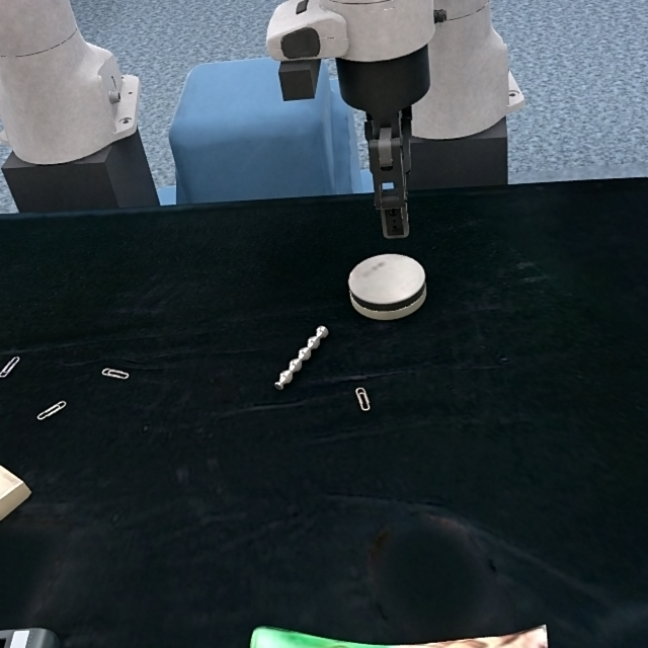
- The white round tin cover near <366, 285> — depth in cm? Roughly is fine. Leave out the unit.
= 92
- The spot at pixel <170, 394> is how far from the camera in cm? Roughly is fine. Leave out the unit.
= 87
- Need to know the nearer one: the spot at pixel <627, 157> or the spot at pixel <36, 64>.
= spot at pixel <36, 64>
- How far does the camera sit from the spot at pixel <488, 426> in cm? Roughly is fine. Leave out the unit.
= 80
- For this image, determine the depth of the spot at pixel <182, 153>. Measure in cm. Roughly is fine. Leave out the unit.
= 125
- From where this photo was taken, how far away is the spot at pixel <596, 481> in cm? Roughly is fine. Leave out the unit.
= 74
